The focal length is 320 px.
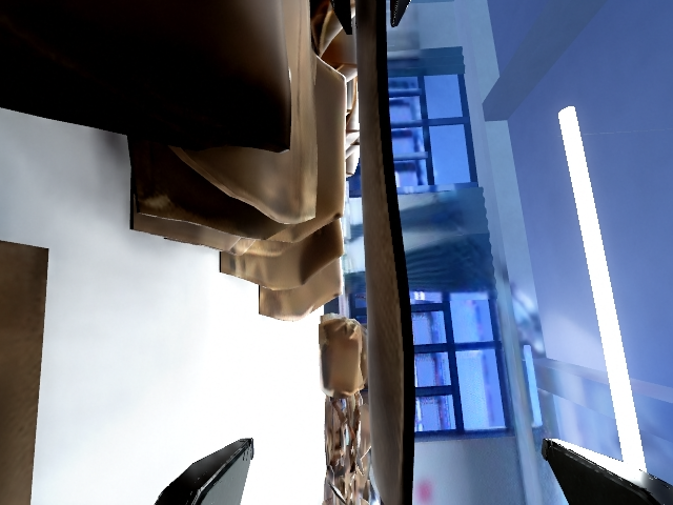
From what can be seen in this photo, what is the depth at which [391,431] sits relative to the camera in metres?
0.155

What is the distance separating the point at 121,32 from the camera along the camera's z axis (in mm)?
216

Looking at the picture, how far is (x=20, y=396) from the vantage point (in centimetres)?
14.4

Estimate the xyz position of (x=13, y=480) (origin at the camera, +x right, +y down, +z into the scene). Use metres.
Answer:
(-0.139, 0.098, 0.144)

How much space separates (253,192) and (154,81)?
124 mm

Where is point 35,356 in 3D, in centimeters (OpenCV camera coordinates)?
(-13.4, 4.6, 14.9)

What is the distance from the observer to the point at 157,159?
0.277 m

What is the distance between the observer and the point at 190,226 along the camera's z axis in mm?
363

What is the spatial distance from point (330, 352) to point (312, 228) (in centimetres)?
138.8

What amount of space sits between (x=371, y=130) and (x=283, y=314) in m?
0.596

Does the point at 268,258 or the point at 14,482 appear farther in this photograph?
the point at 268,258

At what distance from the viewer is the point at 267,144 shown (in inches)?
12.81

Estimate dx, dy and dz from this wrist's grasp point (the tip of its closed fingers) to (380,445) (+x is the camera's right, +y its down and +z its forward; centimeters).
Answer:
(0.6, 4.9, 8.1)

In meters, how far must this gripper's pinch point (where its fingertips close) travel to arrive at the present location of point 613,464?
0.050

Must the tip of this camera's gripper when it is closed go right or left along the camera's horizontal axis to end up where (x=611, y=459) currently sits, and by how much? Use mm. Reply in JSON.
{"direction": "right", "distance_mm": 47}

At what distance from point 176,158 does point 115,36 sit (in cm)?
9.8

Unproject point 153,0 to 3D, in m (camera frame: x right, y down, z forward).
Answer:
(-0.130, -0.179, 0.234)

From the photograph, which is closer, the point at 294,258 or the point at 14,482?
the point at 14,482

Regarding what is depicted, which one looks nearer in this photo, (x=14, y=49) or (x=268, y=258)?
(x=14, y=49)

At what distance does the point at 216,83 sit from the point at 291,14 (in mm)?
252

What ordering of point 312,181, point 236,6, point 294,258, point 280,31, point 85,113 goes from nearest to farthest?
point 85,113
point 236,6
point 280,31
point 312,181
point 294,258

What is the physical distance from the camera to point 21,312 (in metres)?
0.141

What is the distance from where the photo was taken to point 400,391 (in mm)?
147

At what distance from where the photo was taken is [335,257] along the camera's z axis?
2.192ft

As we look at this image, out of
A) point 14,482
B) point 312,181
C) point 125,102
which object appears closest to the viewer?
point 14,482

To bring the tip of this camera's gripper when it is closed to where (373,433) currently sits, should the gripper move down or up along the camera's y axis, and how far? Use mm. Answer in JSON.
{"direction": "down", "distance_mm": 48}

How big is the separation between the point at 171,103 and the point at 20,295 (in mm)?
163
